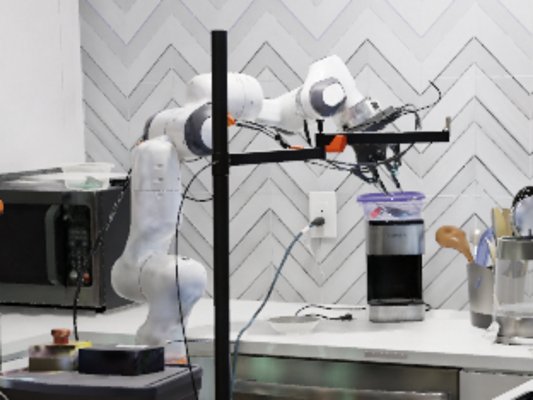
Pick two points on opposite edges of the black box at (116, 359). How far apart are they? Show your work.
Actual size ≈ 17.8 cm
Edge pixels: (78, 359), (165, 359)
Size in pixels = 165 − 78 = 87 px
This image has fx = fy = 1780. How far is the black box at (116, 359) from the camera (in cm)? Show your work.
Depth = focal length × actual size / size in pixels = 1780 × 17.8 / 87 = 364.2 cm
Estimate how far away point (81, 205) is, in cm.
461.2
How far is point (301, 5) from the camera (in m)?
4.690
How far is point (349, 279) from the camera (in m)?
4.759
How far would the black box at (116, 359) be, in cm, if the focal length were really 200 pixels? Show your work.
Depth = focal length × actual size / size in pixels = 200 × 17.8 / 87 = 40.9 cm
